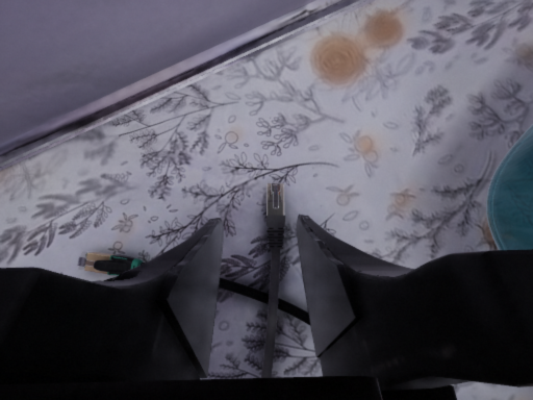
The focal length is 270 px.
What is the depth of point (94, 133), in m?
0.191
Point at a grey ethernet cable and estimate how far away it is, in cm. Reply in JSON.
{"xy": [268, 367], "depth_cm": 16.1}
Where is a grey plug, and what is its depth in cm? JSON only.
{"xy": [273, 208], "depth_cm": 17.8}
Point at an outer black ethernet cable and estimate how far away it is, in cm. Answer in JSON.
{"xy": [257, 294], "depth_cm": 17.5}
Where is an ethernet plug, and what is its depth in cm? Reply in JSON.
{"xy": [119, 260], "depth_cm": 17.3}
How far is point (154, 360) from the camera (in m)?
0.064
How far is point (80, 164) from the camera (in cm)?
18.9
